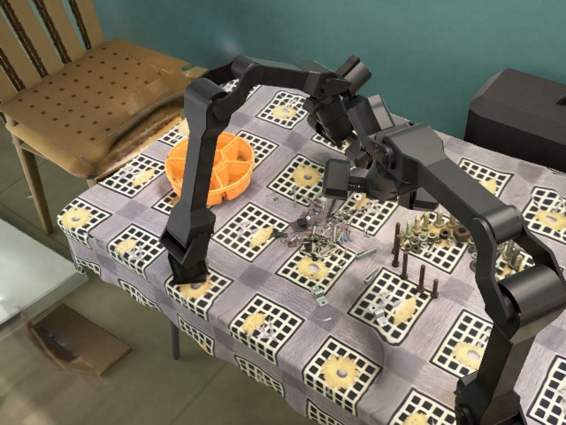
- So how far away from us is point (x=57, y=198) in this picture (m)? A rough figure will do.
- 2.3 meters
- So how far away from us is point (x=92, y=216) in this picture (m)? A rough figure will do.
- 1.4 meters
- So how far away from us is point (x=503, y=169) in this picture (m)? A rough figure will do.
- 1.4 meters
- So how far away from us is point (x=301, y=410) in this picture (m)? A rough figure will do.
- 1.2 meters
- So how far away from us is point (x=369, y=52) in this picture (m)? A rough figure will do.
- 1.9 meters
- So how far away from us is point (x=507, y=260) in this picture (m)? A rough figure will do.
- 1.2 meters
- Please report the distance between the lens and point (x=80, y=233). (in m) A rough figure will do.
- 1.3 meters
